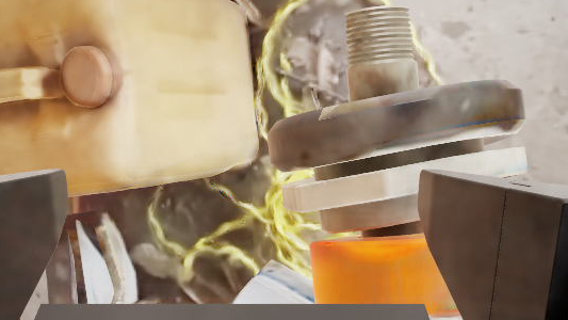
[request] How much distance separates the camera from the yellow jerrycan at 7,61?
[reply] about 89.1 cm
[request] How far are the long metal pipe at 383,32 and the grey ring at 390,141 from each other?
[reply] about 3.5 cm
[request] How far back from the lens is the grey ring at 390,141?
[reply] about 22.1 cm
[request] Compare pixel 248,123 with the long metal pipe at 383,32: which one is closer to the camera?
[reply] the long metal pipe at 383,32
